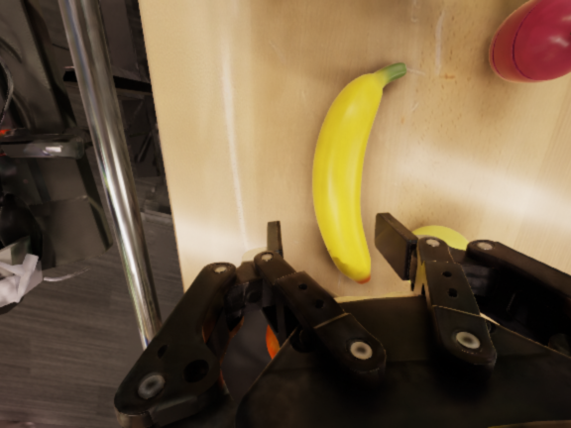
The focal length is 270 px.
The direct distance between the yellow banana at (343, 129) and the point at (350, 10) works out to 8.6 centimeters.
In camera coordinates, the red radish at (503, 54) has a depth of 18.1 centimeters.
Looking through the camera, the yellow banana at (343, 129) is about 18.3 centimeters away.
